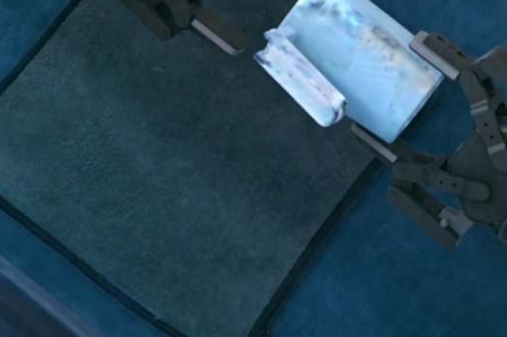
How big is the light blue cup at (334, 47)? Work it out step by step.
Actual size ≈ 10.5 cm
Edges: (293, 6), (409, 122)
Size in the image = √((409 − 293)² + (122 − 6)²) = 164 px
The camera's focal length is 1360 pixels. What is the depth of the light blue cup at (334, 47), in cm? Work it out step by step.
Depth = focal length × actual size ÷ size in the image = 1360 × 10.5 ÷ 164 = 87.1 cm
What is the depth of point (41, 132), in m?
1.103
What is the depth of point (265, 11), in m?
1.122
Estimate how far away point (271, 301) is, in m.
1.075
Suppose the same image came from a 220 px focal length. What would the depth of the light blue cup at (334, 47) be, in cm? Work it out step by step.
Depth = focal length × actual size ÷ size in the image = 220 × 10.5 ÷ 164 = 14.1 cm
